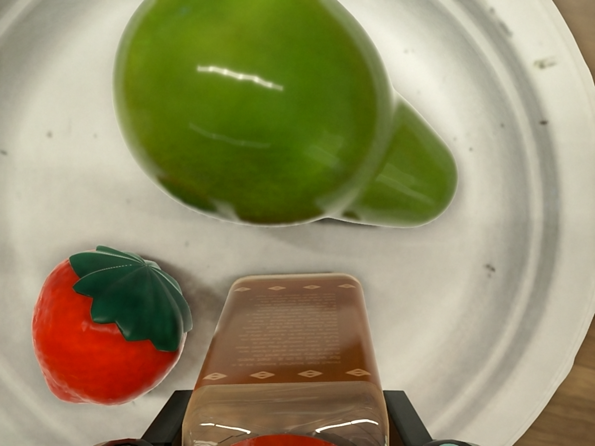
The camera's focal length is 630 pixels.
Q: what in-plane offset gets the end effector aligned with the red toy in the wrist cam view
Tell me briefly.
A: Needs 46 mm left and 16 mm up to point at the red toy.
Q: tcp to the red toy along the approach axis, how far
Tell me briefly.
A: Close to 7 mm.
